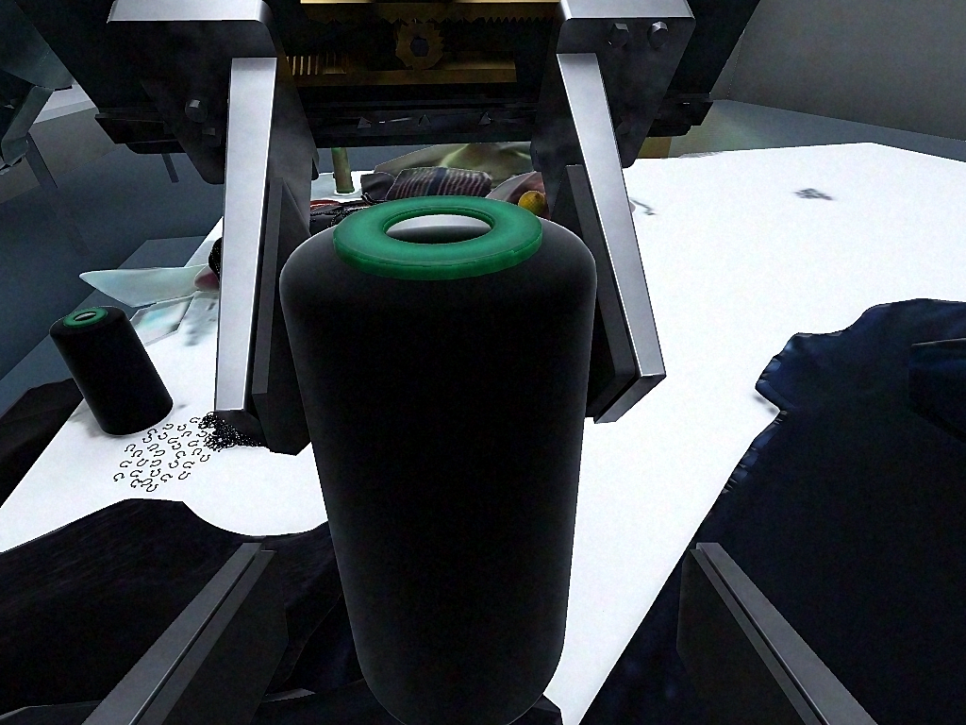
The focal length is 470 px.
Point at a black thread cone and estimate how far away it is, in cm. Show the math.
Position in the image: (448, 597)
Edges: (315, 460), (581, 460)
Size in the image = 581 - 315 = 266 px
Physical size: about 4.2 cm
Distance from the camera = focal length * physical size / size in the image = 470 * 4.2 / 266 = 7.4 cm
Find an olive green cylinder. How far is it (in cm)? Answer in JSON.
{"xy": [341, 180], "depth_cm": 107.7}
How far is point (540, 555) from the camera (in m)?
0.080
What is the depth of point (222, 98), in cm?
9.5
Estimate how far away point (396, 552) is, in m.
0.072
